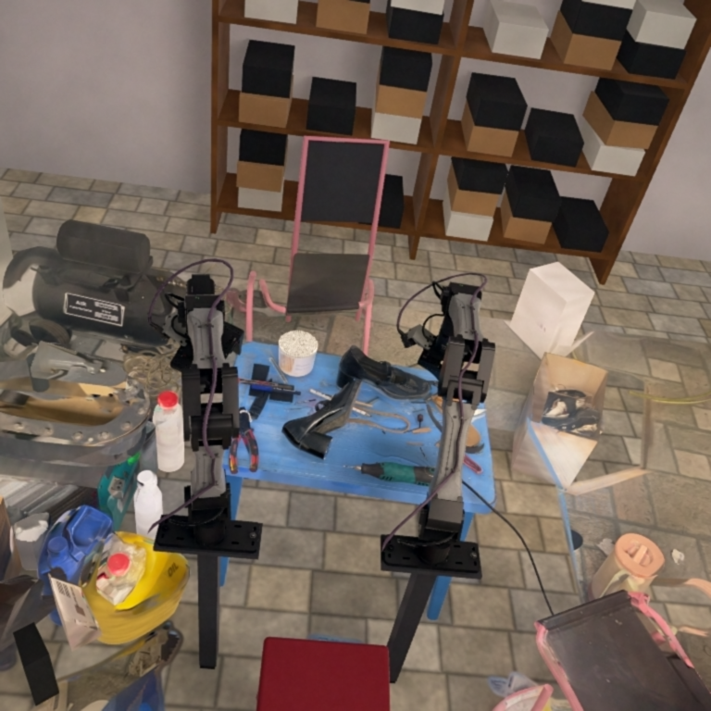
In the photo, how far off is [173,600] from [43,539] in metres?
0.39

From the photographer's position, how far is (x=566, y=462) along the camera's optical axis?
239.2 cm

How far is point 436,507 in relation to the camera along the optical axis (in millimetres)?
1442

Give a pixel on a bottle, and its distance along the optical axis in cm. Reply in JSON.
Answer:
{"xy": [167, 431], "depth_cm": 215.6}

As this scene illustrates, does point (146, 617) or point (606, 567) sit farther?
point (606, 567)

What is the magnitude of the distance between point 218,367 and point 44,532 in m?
1.00

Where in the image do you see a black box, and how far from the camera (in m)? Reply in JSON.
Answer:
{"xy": [38, 684], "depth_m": 1.669}

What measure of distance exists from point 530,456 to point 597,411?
0.28 m

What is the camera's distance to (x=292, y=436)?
66.47 inches

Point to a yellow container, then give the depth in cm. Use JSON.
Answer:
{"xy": [132, 613], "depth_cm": 172.6}

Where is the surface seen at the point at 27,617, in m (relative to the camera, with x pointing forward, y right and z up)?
(1.702, -0.761, -0.608)

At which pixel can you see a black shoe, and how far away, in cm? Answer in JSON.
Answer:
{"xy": [319, 423], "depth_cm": 170.7}

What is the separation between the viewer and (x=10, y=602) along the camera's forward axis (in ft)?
5.04

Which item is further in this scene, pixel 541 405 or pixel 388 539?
pixel 541 405

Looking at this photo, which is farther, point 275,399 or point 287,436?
point 275,399

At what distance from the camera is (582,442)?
2.31m

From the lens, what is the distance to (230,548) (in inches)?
57.82

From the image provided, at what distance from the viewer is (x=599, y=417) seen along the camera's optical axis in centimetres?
239.0

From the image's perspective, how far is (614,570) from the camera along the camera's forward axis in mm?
2033

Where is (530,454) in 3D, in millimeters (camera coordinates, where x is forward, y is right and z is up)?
(2416, 577, -324)

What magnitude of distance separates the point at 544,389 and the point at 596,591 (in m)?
0.80
